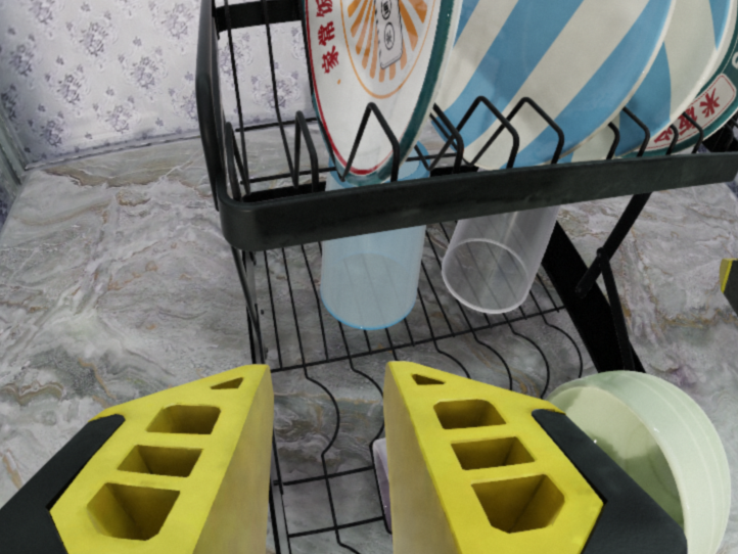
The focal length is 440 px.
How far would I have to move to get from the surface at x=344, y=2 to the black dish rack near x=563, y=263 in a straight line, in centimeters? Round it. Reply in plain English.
It comes to 29 cm.
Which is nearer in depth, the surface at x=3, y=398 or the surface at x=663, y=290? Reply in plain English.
Going with the surface at x=3, y=398.
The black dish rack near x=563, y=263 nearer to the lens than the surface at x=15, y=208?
yes
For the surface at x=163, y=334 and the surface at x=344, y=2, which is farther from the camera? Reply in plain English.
The surface at x=163, y=334.
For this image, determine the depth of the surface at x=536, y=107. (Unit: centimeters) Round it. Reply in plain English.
It's roughly 15 cm from the lens.
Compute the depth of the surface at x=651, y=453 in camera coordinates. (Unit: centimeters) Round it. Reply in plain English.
Close to 24 cm.
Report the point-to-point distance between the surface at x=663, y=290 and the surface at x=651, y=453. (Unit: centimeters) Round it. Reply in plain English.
My estimate is 27 cm.
